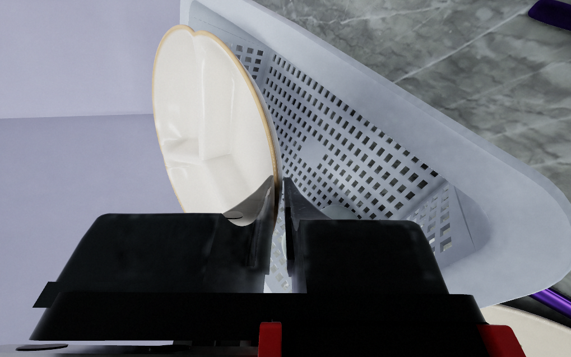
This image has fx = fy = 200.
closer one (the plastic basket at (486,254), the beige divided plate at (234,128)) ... plastic basket
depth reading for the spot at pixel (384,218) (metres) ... 0.234
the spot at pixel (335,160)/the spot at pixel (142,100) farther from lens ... spot at pixel (142,100)
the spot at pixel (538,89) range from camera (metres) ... 0.137
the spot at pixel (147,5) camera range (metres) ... 0.410
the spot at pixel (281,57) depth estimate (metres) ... 0.278
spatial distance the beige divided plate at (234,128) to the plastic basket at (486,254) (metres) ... 0.182
